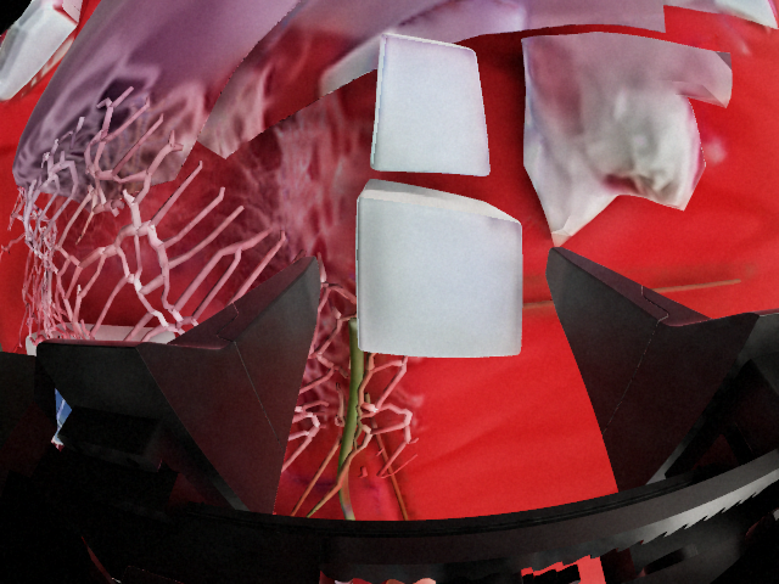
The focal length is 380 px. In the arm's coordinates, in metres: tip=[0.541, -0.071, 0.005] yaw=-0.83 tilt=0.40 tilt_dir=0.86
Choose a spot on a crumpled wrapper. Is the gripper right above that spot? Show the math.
Crumpled wrapper: at (600, 101)
Where the gripper would land: (432, 254)
Error right in the picture ≈ 0.057 m
Error up in the picture ≈ 0.054 m
Picture right, in the arm's axes = (cos(yaw), sin(yaw)) = (cos(-0.83), sin(-0.83)) = (0.675, -0.738)
Picture up, in the arm's axes = (-sin(yaw), cos(yaw)) = (0.738, 0.675)
Move = error right · picture right + error up · picture up = 0.057 · (0.675, -0.738) + 0.054 · (0.738, 0.675) = (0.078, -0.006) m
Target = tip + move = (0.541, -0.071) + (0.078, -0.006) = (0.619, -0.077) m
Length of the move = √(0.078² + (-0.006)²) = 0.078 m
Lined up (within 0.02 m)? 0.078 ≥ 0.02, so no
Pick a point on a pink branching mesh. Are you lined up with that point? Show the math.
Pink branching mesh: at (171, 146)
Where the gripper would land: (432, 254)
Error right in the picture ≈ -0.082 m
Error up in the picture ≈ 0.045 m
Picture right, in the arm's axes = (cos(yaw), sin(yaw)) = (cos(-0.83), sin(-0.83)) = (0.675, -0.738)
Picture up, in the arm's axes = (-sin(yaw), cos(yaw)) = (0.738, 0.675)
Move = error right · picture right + error up · picture up = -0.082 · (0.675, -0.738) + 0.045 · (0.738, 0.675) = (-0.022, 0.091) m
Target = tip + move = (0.541, -0.071) + (-0.022, 0.091) = (0.519, 0.020) m
Length of the move = √((-0.022)² + 0.091²) = 0.094 m
Lined up (within 0.02 m)? 0.094 ≥ 0.02, so no
